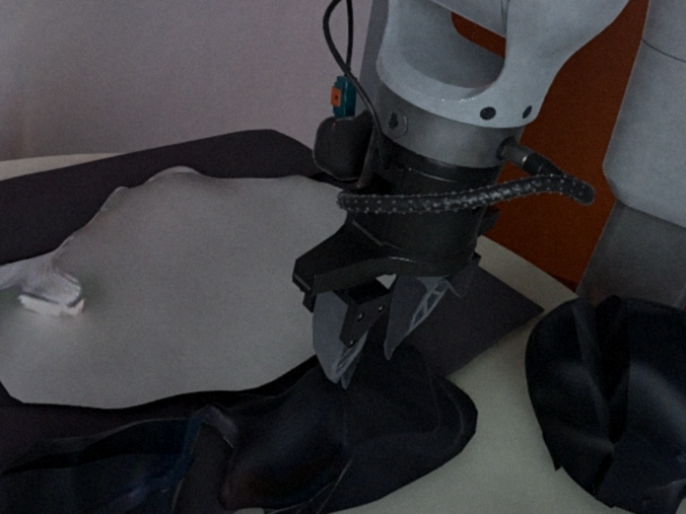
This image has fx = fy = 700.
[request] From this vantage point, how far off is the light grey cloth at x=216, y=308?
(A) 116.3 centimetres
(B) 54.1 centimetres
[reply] (B) 54.1 centimetres
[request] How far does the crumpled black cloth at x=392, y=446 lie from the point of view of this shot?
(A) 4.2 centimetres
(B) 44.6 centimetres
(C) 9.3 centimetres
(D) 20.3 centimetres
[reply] (B) 44.6 centimetres
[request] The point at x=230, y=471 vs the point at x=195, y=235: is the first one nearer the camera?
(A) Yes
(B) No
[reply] (A) Yes
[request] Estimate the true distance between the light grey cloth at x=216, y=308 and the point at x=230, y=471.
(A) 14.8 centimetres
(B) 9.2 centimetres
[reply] (A) 14.8 centimetres
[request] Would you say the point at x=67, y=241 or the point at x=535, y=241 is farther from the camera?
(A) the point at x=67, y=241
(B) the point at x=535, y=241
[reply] (B) the point at x=535, y=241
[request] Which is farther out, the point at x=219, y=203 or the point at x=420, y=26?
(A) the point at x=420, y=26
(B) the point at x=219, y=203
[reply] (B) the point at x=219, y=203
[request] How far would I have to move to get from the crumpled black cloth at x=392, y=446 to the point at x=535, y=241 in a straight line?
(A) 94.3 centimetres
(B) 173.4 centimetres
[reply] (B) 173.4 centimetres
